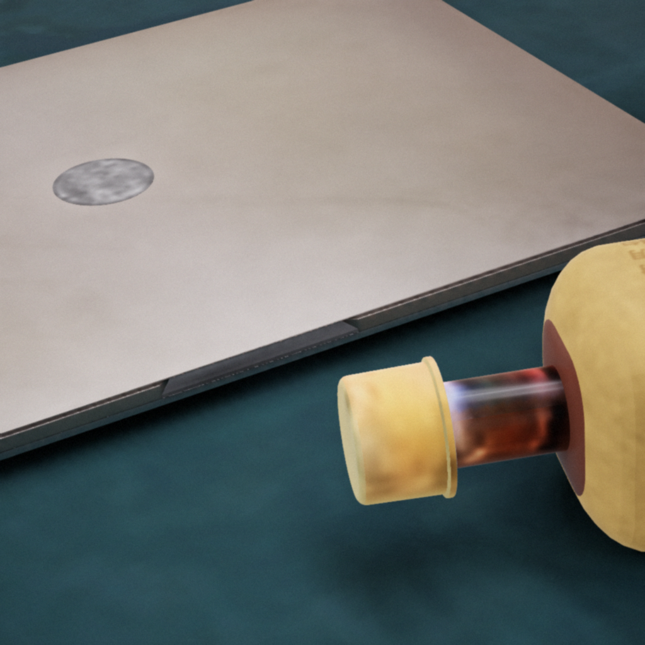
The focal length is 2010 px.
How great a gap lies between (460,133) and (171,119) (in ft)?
0.300

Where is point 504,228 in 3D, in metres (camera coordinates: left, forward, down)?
(-0.050, 0.549, -0.026)

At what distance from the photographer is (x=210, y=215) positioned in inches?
22.31

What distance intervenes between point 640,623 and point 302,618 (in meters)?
0.073

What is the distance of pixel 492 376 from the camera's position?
44.0 centimetres

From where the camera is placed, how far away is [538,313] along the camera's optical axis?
0.537m

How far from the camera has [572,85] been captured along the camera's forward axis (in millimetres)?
626

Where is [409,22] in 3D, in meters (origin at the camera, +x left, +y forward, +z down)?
(-0.029, 0.677, -0.101)

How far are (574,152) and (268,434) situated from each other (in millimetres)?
145

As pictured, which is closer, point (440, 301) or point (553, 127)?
point (440, 301)

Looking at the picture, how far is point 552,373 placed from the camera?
0.439 metres

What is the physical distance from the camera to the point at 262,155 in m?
0.597

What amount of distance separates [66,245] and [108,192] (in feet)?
0.104

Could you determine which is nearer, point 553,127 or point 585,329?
point 585,329

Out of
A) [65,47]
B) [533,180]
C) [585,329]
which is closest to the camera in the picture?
[585,329]

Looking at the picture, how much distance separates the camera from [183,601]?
44.4cm

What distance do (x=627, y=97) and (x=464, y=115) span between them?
6.7cm

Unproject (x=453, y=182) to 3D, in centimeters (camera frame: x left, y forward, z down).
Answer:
(-3.8, 57.3, -4.0)

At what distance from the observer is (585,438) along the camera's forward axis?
42.7 cm

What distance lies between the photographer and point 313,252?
545 mm

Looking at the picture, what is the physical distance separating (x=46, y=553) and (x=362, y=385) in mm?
88

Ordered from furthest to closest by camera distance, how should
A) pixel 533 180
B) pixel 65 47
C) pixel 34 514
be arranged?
pixel 65 47 > pixel 533 180 > pixel 34 514
